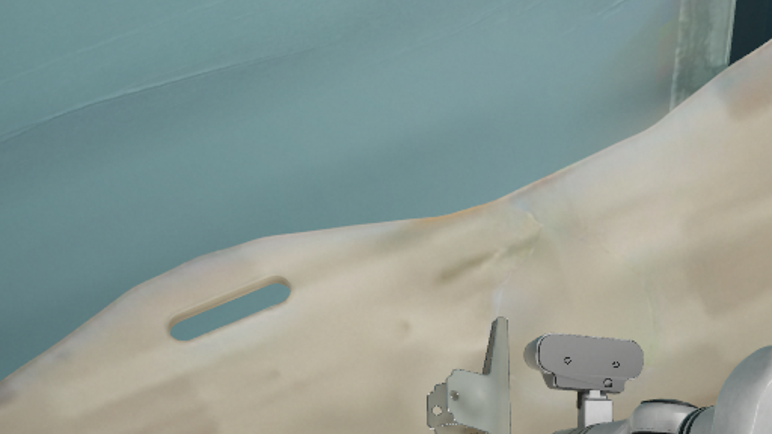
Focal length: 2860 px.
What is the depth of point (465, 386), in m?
2.568
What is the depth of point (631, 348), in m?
2.405
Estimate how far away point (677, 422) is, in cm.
225.2
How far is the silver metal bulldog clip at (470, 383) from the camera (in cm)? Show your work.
Actual size: about 6.3 cm
Edges: (440, 383), (509, 383)
Size in pixels = 509 - 440 = 69 px
Depth = focal length * actual size / size in pixels = 2860 * 6.3 / 69 = 261.1 cm
